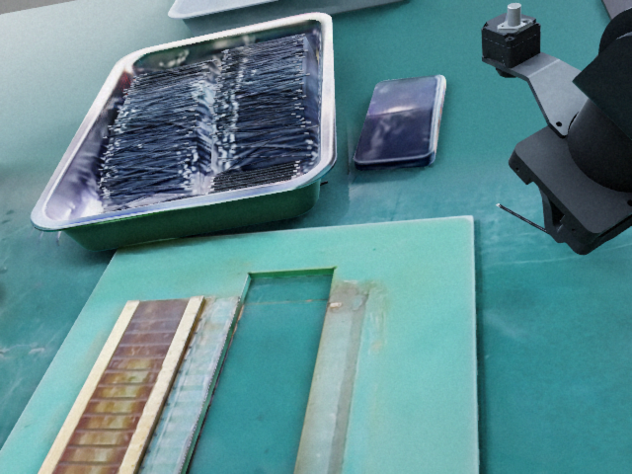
<question>distance from camera to the green jig at pixel (397, 366) in metres? Answer in a sentence.</question>
<answer>The depth of the green jig at pixel (397, 366) is 0.429 metres.</answer>
<question>For this image, determine the depth of the dark phone at pixel (392, 113). Answer in metres. Answer in a sentence.</question>
<answer>Along the camera's viewing axis, the dark phone at pixel (392, 113) is 0.671 metres out.</answer>
<question>If I'm looking through this camera, how far away is pixel (531, 155) in metres? Answer in a sentence.</question>
<answer>The camera depth at pixel (531, 155) is 0.377 metres.</answer>
<question>How far away does pixel (579, 356) sit from the point where this was shot in metres? Answer in a sentence.</question>
<answer>Pixel (579, 356) is at a depth of 0.412 metres.</answer>
<question>Range to pixel (426, 446) in metres? Answer in a sentence.</question>
<answer>Seen from the camera, pixel (426, 446) lies at a depth of 0.380 metres.</answer>
<question>What's the depth of pixel (397, 224) in this frame in metres? Answer in a sentence.</question>
<answer>Seen from the camera, pixel (397, 224) lies at a depth of 0.540 metres.</answer>
